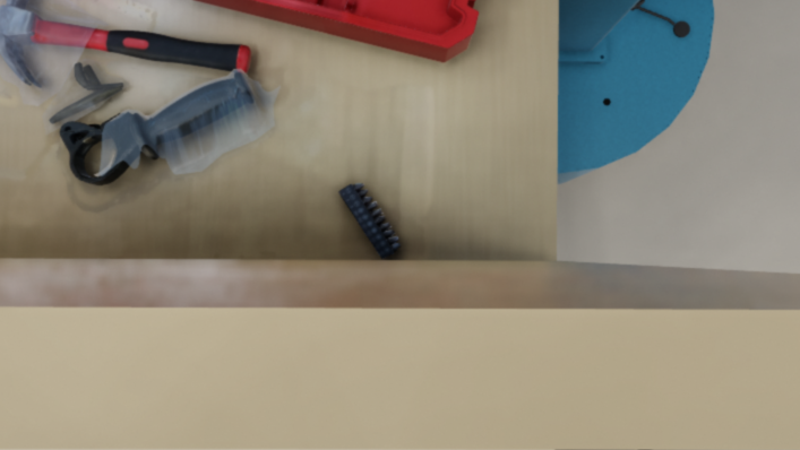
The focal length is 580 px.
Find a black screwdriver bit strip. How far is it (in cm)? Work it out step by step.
Position in the image: (347, 193)
Opposite edges: (349, 185), (393, 252)
Span in pixels = √((393 − 349)² + (252 − 185)²) = 80 px
Real span ≈ 7.2 cm
Distance from the camera = focal length × real span ÷ span in pixels = 580 × 7.2 ÷ 80 = 52.2 cm
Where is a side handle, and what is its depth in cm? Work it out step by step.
Position in the image: (125, 137)
Opposite edges: (70, 167), (274, 102)
Span in pixels = √((274 − 70)² + (167 − 102)²) = 214 px
Real span ≈ 18.7 cm
Distance from the camera = focal length × real span ÷ span in pixels = 580 × 18.7 ÷ 214 = 50.7 cm
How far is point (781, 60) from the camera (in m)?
1.292
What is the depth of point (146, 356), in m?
0.072
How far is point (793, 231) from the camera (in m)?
1.285
